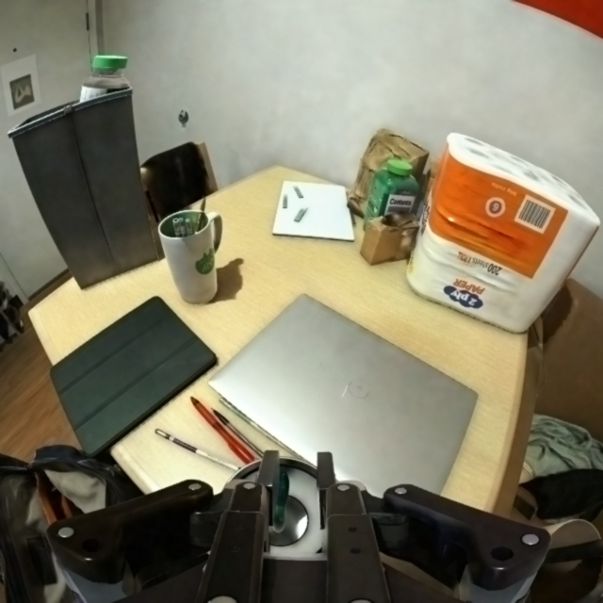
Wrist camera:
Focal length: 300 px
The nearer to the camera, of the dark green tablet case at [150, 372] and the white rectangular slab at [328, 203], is the dark green tablet case.
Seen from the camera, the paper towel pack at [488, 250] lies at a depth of 43.3 centimeters.
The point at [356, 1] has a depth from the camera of 48.3 centimeters.
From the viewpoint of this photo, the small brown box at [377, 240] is 57.3 centimeters away.
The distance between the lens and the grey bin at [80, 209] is 40.9 centimeters.
